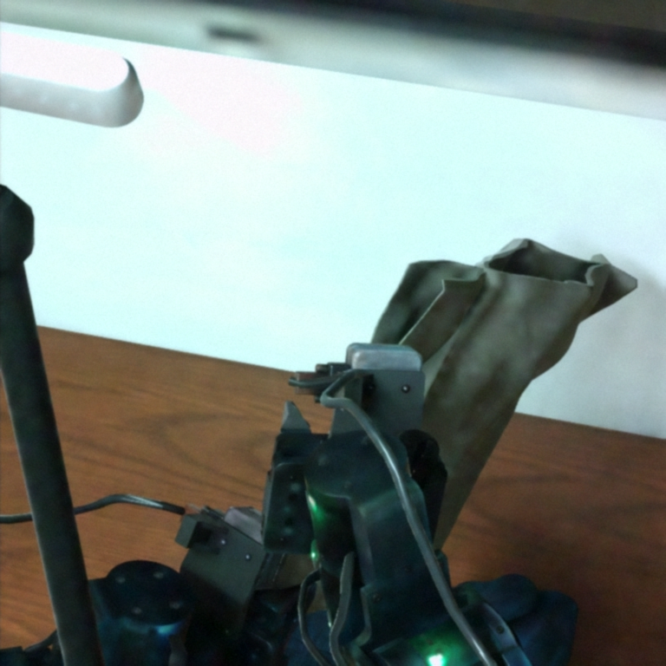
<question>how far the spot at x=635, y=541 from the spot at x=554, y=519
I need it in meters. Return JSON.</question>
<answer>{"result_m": 0.07}</answer>
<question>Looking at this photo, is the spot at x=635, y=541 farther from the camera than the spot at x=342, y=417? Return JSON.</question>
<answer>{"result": true}</answer>
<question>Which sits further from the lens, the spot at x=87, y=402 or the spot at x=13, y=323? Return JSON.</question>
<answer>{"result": "spot at x=87, y=402"}</answer>
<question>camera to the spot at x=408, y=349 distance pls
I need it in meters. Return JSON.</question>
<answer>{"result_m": 1.37}</answer>
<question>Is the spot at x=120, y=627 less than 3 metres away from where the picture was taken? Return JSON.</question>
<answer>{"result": true}</answer>
